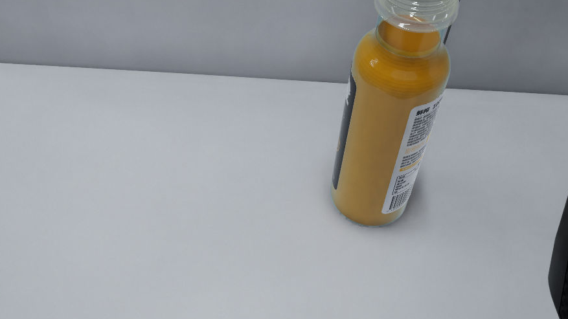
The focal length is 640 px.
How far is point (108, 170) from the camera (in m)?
0.460
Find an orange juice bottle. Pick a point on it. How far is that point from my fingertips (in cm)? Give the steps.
Where the fingertips would meet: pixel (274, 228), depth: about 11.4 cm
Orange juice bottle: pixel (388, 156), depth: about 37.1 cm
Forward = object depth - fingertip depth = 37.1 - 11.4 = 25.7 cm
Right of the fingertips: about 7.7 cm
Down from the fingertips: about 0.5 cm
Distance = sqrt(forward^2 + right^2 + down^2) = sqrt(25.7^2 + 7.7^2 + 0.5^2) = 26.8 cm
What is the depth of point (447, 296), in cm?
39.6
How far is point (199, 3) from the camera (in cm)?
47.1
